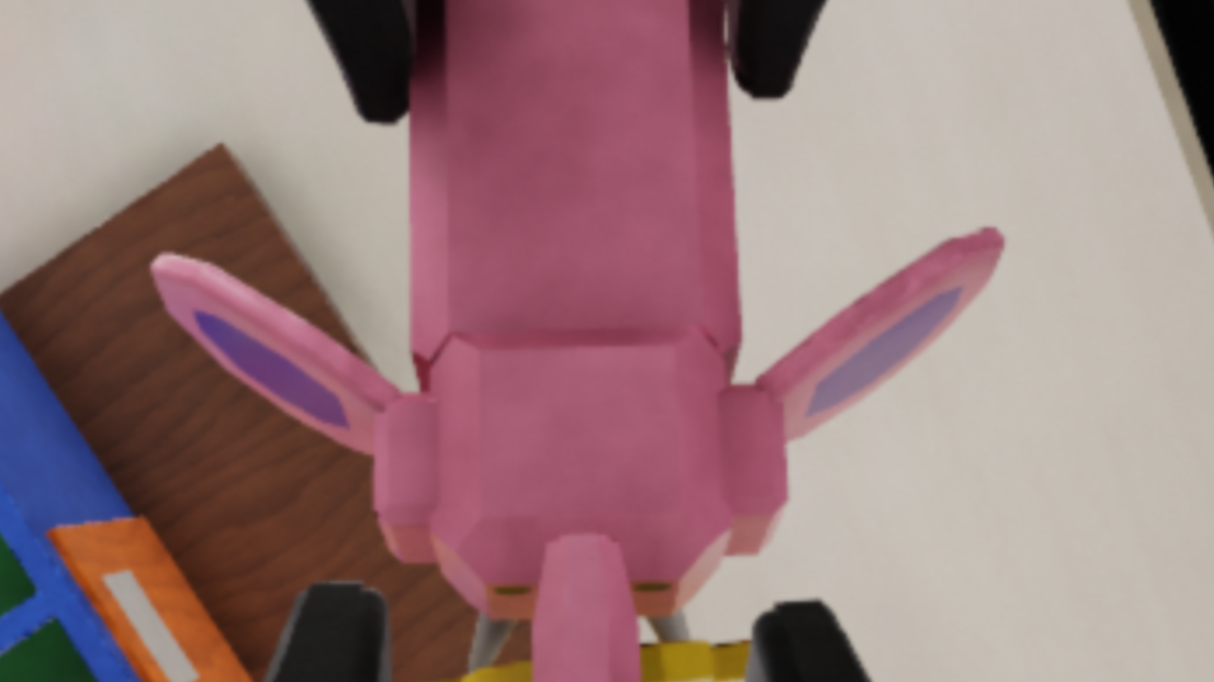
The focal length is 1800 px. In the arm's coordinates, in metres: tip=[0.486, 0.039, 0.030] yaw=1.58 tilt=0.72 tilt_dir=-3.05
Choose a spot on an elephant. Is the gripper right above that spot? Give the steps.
Elephant: at (551, 480)
Spot straight below the gripper: (555, 666)
Gap right in the image ~ -0.001 m
Gap up in the image ~ 0.015 m
Image right, in the arm's axes = (cos(yaw), sin(yaw)) = (cos(1.58), sin(1.58)) = (-0.009, 1.000)
Image up, in the arm's axes = (-sin(yaw), cos(yaw)) = (-1.000, -0.009)
Move = gap right * image right + gap up * image up = -0.001 * (-0.009, 1.000) + 0.015 * (-1.000, -0.009) = (-0.015, -0.001) m
Target = tip + move = (0.486, 0.039) + (-0.015, -0.001) = (0.471, 0.038) m
Distance to move = sqrt((-0.015)**2 + (-0.001)**2) = 0.015 m
Lined up (within 0.02 m)? 0.015 < 0.02, so yes
